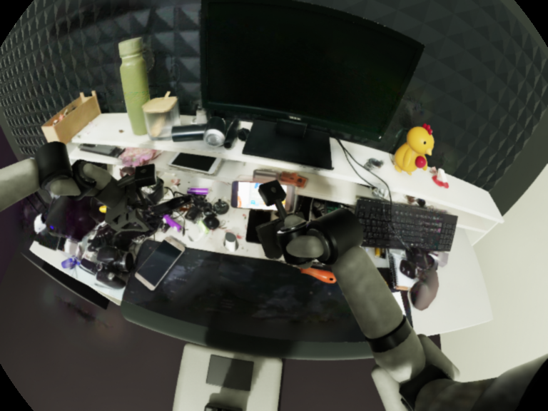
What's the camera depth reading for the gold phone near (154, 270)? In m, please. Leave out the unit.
0.485
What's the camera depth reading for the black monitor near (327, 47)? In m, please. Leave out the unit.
0.333
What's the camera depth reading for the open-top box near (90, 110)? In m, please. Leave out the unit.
0.529
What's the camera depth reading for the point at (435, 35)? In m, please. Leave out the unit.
0.348
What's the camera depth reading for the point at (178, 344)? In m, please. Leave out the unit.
0.938
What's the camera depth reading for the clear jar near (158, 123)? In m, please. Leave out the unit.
0.465
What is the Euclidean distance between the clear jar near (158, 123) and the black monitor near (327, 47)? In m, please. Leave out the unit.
0.425
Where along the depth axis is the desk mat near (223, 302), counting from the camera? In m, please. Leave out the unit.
0.476
